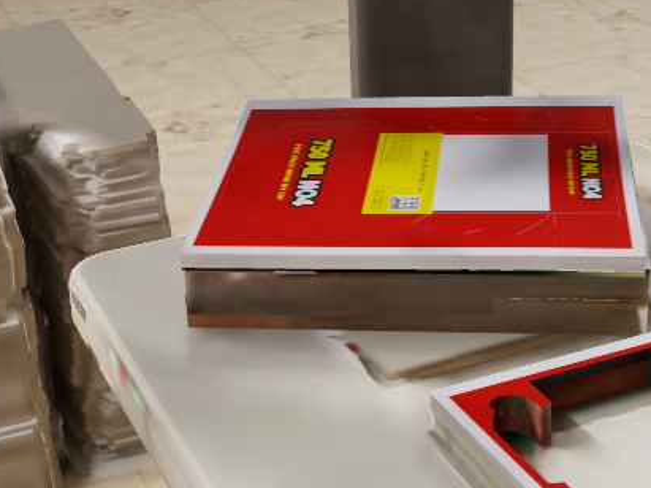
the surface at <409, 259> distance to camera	40.9in
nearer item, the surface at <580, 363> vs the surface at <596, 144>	the surface at <580, 363>
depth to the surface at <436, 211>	43.2in
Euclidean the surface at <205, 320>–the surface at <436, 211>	7.9in
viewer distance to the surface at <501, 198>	43.6in
